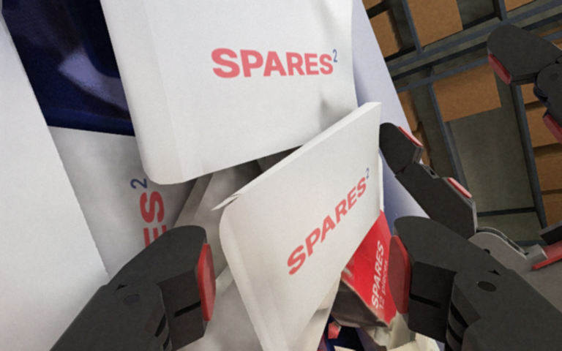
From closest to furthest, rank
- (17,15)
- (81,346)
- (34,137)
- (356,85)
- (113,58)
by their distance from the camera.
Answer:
(81,346) < (34,137) < (17,15) < (113,58) < (356,85)

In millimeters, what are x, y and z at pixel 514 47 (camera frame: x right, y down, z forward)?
(205, -113, 264)

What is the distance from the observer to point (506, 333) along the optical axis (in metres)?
0.091

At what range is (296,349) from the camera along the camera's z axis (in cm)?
25.7

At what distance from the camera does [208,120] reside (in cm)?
17.9

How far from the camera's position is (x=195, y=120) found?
0.172 m

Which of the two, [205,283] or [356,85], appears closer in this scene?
[205,283]

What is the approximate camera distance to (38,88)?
0.190m

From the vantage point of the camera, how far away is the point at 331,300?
12.58 inches

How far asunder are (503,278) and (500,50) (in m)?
0.244

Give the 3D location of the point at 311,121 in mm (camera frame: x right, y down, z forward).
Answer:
(26, -46, 255)

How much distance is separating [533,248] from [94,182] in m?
0.365

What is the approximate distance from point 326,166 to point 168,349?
0.161 m

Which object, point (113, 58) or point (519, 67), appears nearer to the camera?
point (113, 58)

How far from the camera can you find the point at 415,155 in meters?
0.318

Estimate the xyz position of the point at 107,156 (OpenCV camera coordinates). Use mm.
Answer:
(-109, -12, 188)

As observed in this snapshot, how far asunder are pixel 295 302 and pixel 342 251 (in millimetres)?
78

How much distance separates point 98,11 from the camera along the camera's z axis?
23.1cm

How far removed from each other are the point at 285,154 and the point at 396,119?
76.2cm

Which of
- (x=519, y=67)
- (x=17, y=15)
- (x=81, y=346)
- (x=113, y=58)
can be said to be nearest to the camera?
(x=81, y=346)

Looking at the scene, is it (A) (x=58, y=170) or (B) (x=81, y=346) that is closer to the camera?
(B) (x=81, y=346)

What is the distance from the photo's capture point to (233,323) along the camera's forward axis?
203 millimetres

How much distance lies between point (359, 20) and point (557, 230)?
2.313 ft
